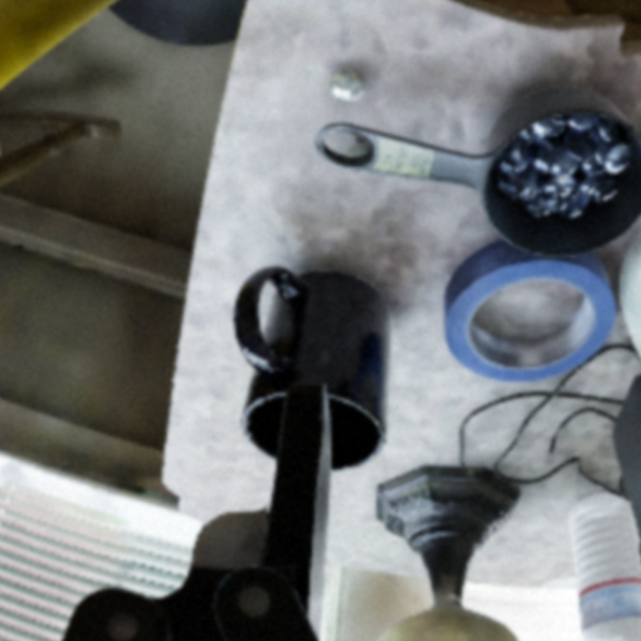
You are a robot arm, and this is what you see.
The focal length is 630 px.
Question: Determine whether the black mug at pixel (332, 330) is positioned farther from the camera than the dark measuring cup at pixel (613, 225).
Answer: Yes.

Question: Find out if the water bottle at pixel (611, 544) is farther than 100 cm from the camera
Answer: No.

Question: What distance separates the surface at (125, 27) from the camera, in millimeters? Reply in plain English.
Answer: The z-distance from the camera to the surface at (125, 27) is 836 mm.

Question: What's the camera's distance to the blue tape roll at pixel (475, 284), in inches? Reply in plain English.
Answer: From the lens, the blue tape roll at pixel (475, 284) is about 13.7 in away.

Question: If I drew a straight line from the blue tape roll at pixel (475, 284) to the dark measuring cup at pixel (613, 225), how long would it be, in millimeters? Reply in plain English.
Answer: The distance separating the blue tape roll at pixel (475, 284) and the dark measuring cup at pixel (613, 225) is roughly 85 mm.

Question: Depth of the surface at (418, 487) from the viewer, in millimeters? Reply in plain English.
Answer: From the viewpoint of this photo, the surface at (418, 487) is 539 mm away.

